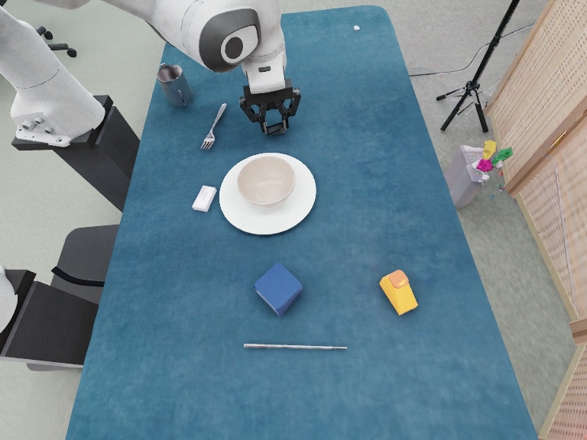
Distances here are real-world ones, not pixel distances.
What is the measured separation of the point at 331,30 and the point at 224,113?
444 mm

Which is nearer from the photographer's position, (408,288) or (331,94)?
(408,288)

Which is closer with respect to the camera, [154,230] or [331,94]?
[154,230]

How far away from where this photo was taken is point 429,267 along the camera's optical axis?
578 mm

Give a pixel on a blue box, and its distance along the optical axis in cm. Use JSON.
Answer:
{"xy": [287, 286], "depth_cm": 52.8}

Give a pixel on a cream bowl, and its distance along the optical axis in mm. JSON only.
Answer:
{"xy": [268, 174], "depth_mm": 683}

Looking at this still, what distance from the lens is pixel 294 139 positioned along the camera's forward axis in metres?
0.755

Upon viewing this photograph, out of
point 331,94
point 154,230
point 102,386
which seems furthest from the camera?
point 331,94

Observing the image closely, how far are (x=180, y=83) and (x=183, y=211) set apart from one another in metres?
0.349

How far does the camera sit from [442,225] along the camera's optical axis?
2.024 ft

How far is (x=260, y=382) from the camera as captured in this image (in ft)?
1.667

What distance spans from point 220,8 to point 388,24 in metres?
0.702

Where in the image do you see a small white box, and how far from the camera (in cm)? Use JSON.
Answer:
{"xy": [201, 200], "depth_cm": 67.6}

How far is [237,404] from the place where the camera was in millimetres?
495

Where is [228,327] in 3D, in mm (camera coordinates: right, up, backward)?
(-116, -190, -554)

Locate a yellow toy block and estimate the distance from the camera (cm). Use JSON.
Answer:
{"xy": [390, 285], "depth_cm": 52.6}

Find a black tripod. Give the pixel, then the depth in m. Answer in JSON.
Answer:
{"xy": [470, 85], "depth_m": 1.486}

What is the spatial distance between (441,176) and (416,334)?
34.2cm

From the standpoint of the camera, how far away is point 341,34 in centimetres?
94.2

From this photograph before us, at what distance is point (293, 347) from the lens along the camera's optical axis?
1.722 feet

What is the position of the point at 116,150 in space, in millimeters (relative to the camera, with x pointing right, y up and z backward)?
(-493, 195, -871)

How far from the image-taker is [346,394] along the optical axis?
0.491 meters

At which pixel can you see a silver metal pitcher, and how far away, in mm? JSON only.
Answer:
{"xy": [176, 97], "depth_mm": 813}
